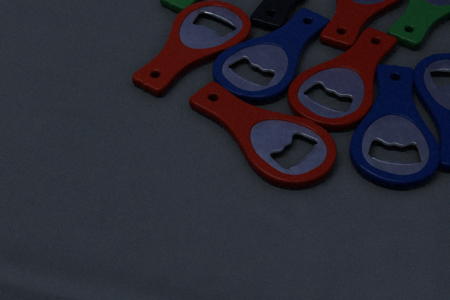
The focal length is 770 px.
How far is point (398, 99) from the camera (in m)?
0.453
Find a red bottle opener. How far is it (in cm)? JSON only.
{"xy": [254, 127], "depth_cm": 44.1}
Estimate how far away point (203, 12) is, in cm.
50.8
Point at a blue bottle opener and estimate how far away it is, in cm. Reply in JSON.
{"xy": [390, 111], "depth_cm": 44.7}
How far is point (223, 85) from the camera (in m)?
0.462
